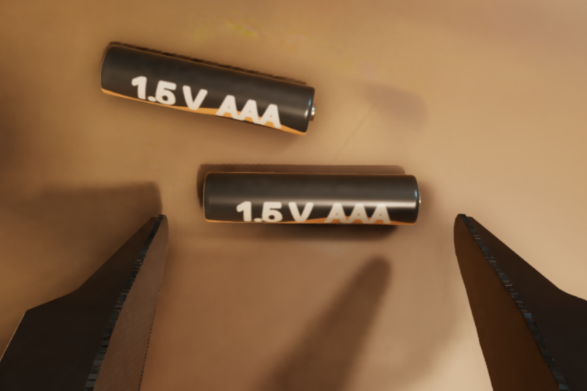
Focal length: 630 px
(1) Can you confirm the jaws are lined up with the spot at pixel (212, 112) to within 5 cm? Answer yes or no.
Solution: yes
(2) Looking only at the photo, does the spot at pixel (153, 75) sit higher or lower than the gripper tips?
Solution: In the photo, the spot at pixel (153, 75) appears higher than the gripper tips.
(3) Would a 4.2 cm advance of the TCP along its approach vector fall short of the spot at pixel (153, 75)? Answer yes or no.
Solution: no
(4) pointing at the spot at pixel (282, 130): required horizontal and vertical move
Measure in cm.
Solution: Needs 0.6 cm to the left and 1.2 cm up to point at the spot at pixel (282, 130).
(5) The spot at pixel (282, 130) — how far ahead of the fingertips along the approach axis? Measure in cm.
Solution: That'd be 1.5 cm.
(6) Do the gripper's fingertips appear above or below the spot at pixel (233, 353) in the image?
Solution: The gripper's fingertips appear above the spot at pixel (233, 353) in the image.
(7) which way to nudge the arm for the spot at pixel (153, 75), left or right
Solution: For the spot at pixel (153, 75), it's left.
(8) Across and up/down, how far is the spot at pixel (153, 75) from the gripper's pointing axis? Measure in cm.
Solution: In the gripper's frame, pointing the fingers straight at the spot at pixel (153, 75) calls for a shift of 3.1 cm to the left and 2.4 cm up.
